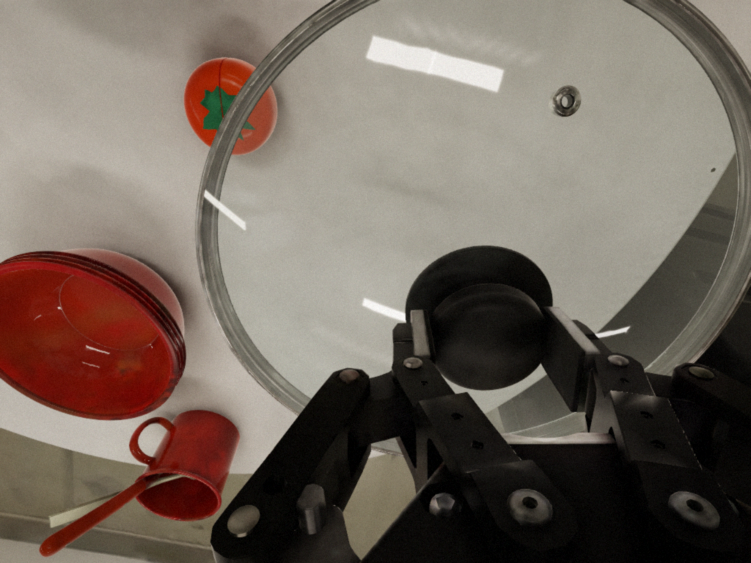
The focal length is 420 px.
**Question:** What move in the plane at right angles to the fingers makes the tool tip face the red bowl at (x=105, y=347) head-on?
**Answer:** Left: 303mm, down: 124mm.

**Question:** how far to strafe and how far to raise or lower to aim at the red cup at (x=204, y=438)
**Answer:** Left: 226mm, down: 232mm.

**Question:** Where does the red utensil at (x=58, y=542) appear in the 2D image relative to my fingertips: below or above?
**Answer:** Below.

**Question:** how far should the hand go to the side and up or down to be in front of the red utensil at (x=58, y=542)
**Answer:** Left: 293mm, down: 232mm.

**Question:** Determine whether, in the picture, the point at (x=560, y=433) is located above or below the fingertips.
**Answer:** Below.

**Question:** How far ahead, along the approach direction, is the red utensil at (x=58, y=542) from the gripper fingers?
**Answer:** Approx. 76mm.

